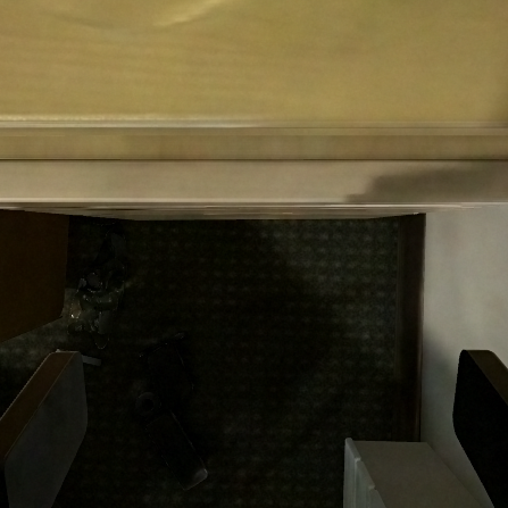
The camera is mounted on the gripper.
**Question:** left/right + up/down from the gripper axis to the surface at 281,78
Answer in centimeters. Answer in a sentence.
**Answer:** Move the gripper 0.5 cm to the right and 7.2 cm up.

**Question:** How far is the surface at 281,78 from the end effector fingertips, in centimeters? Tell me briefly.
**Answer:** Something like 10.3 cm.

